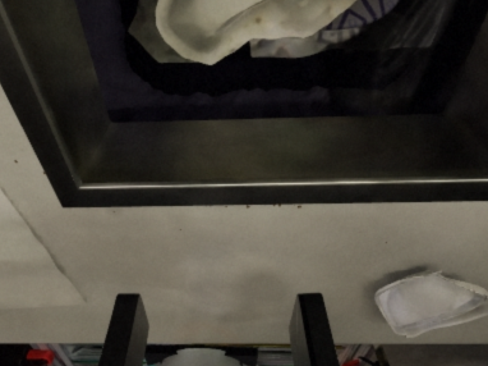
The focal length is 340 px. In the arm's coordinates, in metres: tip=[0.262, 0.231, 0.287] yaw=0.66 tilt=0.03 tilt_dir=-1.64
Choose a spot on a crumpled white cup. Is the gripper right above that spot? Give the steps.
Crumpled white cup: pixel (433, 297)
Spot straight below the gripper: (229, 35)
Offset right in the picture ≈ 0.165 m
Offset up in the picture ≈ -0.141 m
Picture right, in the arm's axes = (cos(yaw), sin(yaw)) = (cos(0.66), sin(0.66)) = (0.790, 0.613)
Picture up, in the arm's axes = (-sin(yaw), cos(yaw)) = (-0.613, 0.790)
Move = offset right × picture right + offset up × picture up = 0.165 × (0.790, 0.613) + (-0.141) × (-0.613, 0.790) = (0.217, -0.010) m
Goal = tip + move = (0.262, 0.231) + (0.217, -0.010) = (0.479, 0.221) m
Distance to move = √(0.217² + (-0.010)²) = 0.217 m
Lined up (within 0.02 m)? 0.217 ≥ 0.02, so no
